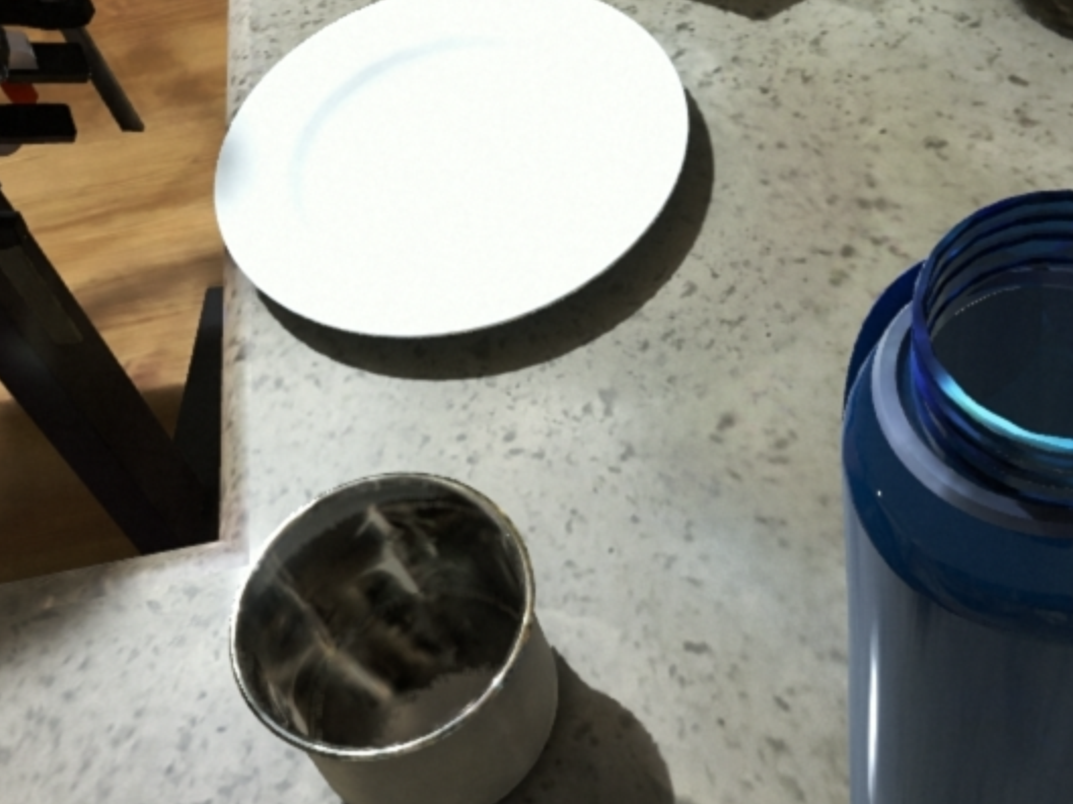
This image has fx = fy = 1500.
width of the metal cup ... 12.0 centimeters
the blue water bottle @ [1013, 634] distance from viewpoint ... 29.7 centimeters
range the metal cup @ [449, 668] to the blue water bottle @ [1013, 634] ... 30.6 centimeters
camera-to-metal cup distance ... 55.6 centimeters
